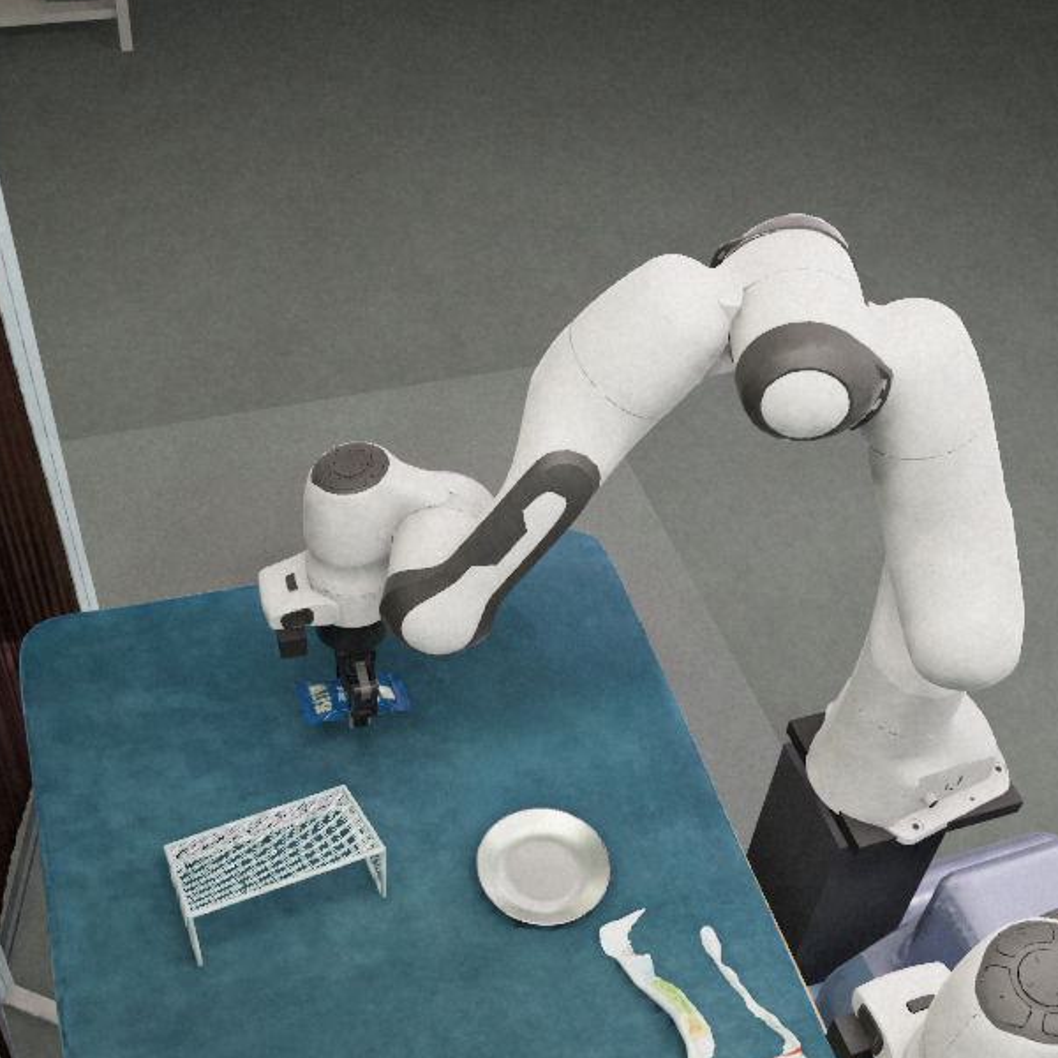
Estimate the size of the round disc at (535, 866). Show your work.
Real size ≈ 13.6 cm
Endpoints: (476, 866), (610, 866)
Apparent size = 610 - 476 = 134 px
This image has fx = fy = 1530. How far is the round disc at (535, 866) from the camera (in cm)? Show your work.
Distance = focal length * real size / apparent size = 1530 * 13.6 / 134 = 155.3 cm
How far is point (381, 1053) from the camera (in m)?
1.41
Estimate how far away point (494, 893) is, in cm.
152.7
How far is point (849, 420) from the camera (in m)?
1.18
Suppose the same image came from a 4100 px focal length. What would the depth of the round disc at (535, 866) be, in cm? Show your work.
Distance = focal length * real size / apparent size = 4100 * 13.6 / 134 = 416.1 cm
